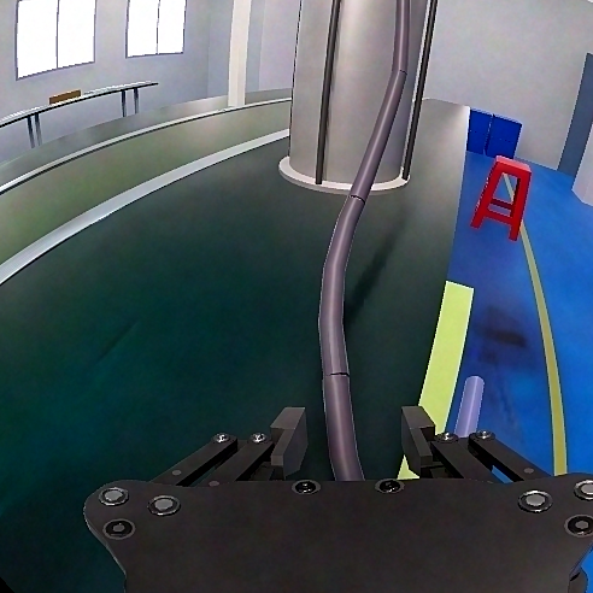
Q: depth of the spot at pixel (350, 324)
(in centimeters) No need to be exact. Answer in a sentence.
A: The spot at pixel (350, 324) is at a depth of 18 centimeters.
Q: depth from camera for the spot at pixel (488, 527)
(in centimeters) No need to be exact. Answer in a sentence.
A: Looking through the camera, the spot at pixel (488, 527) is about 3 centimeters away.
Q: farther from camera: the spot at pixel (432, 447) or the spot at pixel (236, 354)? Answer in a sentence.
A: Seen from the camera, of the spot at pixel (432, 447) and the spot at pixel (236, 354) the further one is the spot at pixel (236, 354).
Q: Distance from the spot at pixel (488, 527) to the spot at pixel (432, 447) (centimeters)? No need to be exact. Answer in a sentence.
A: Measured in 3D, the distance from the spot at pixel (432, 447) to the spot at pixel (488, 527) is 4 centimeters.
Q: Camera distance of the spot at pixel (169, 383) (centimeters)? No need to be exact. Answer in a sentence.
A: The distance from the camera to the spot at pixel (169, 383) is 15 centimeters.
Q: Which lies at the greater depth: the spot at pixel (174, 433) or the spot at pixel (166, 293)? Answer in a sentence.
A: Ranking the spot at pixel (174, 433) and the spot at pixel (166, 293) by depth, the farther comes out as the spot at pixel (166, 293).
